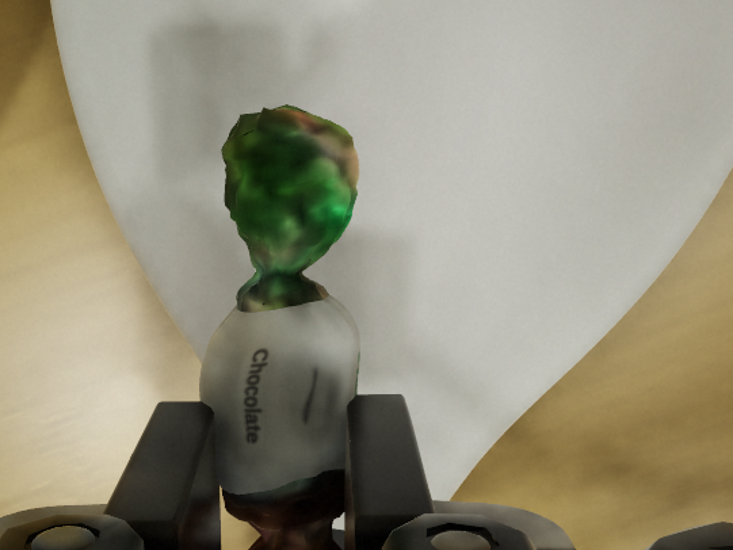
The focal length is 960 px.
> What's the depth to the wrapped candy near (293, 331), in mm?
approximately 110 millimetres
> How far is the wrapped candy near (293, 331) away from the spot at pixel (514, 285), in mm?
approximately 87 millimetres
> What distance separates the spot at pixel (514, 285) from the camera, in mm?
approximately 189 millimetres
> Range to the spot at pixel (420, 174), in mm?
approximately 182 millimetres
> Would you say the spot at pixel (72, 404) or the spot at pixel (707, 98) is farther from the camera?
the spot at pixel (72, 404)
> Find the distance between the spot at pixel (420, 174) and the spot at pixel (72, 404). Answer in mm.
approximately 98 millimetres
